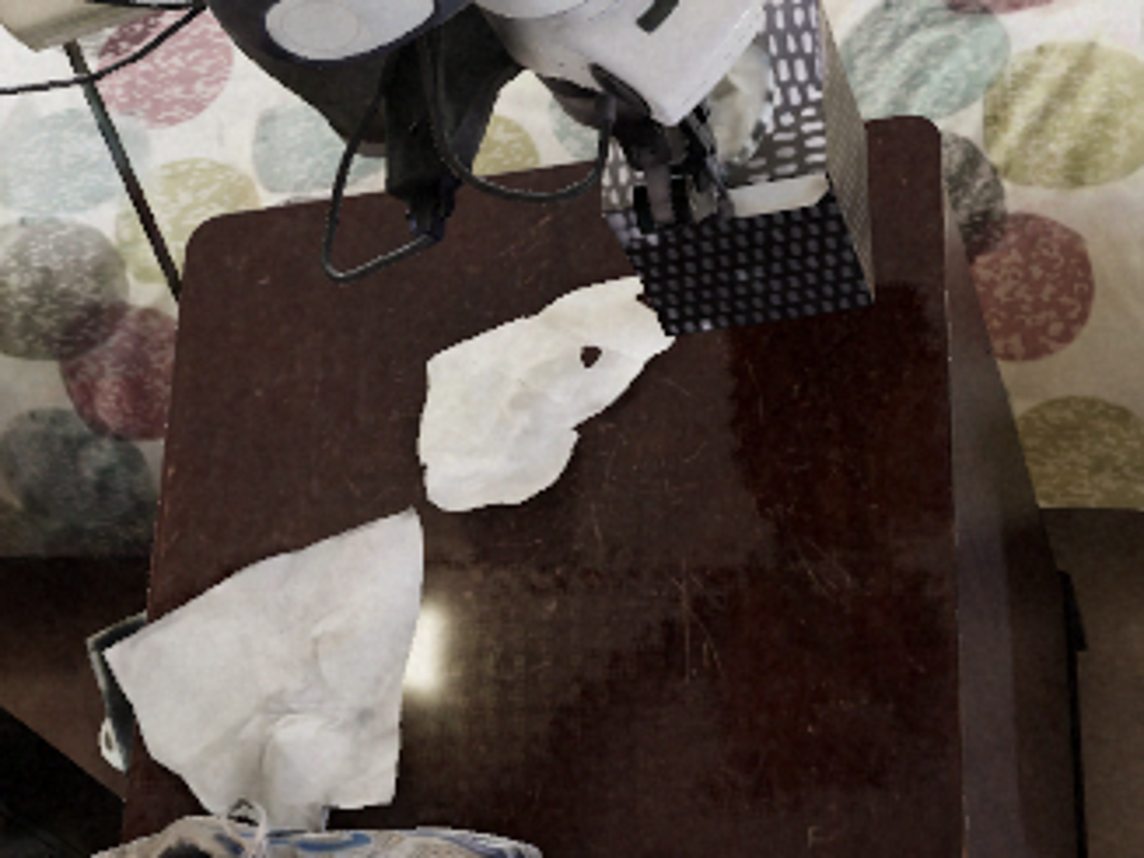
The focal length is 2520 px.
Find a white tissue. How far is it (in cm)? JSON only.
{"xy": [218, 667], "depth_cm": 147.4}
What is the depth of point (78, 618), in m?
2.49
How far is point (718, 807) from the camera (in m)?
1.35
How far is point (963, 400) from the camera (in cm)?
151.1
